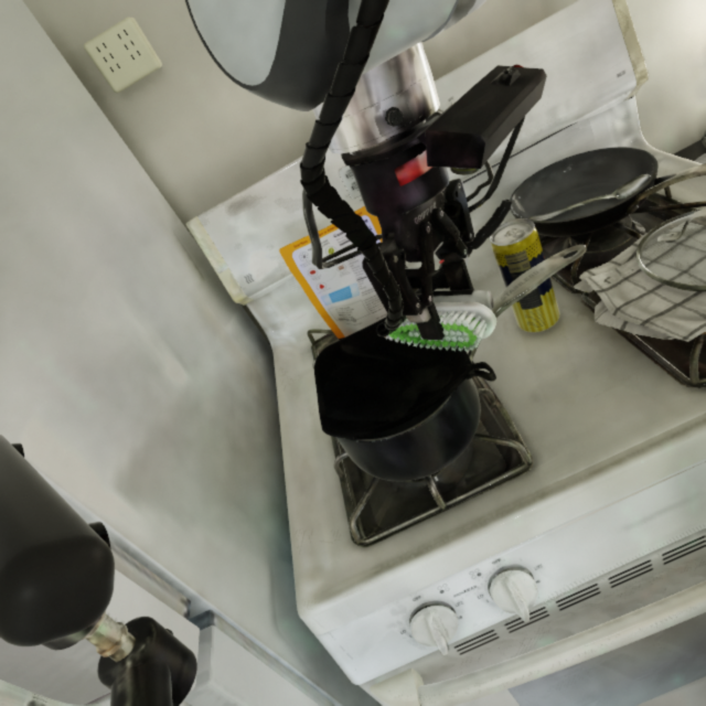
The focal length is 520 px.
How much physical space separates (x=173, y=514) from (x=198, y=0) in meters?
0.397

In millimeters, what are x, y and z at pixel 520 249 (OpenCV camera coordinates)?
(198, -122, 614)

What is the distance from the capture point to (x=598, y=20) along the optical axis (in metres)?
0.790

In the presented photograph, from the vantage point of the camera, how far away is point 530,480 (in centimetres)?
54.3

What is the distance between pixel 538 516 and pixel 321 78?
0.441m

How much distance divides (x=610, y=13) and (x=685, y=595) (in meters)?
0.806

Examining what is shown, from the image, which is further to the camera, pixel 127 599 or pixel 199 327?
pixel 199 327

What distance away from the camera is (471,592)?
1.773 feet

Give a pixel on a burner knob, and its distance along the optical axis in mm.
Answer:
[516, 597], 503 mm

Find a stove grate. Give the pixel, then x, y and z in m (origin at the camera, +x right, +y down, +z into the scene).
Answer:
(523, 449), at (0.178, 0.101, 0.541)

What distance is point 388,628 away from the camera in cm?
54.8

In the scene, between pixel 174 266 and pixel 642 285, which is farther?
pixel 174 266

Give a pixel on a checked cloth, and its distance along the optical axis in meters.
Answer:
[634, 289], 0.589 meters

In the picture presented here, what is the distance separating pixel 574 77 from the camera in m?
0.812

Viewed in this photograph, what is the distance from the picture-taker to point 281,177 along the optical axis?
2.726 ft

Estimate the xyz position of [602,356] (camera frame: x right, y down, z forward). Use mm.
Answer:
(297, 5, 616)

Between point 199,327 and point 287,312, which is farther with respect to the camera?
point 287,312

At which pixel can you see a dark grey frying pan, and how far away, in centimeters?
[601,177], 83.1 centimeters

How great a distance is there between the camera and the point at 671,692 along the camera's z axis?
0.762 metres

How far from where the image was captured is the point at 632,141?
2.952 feet

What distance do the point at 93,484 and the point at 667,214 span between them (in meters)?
0.840
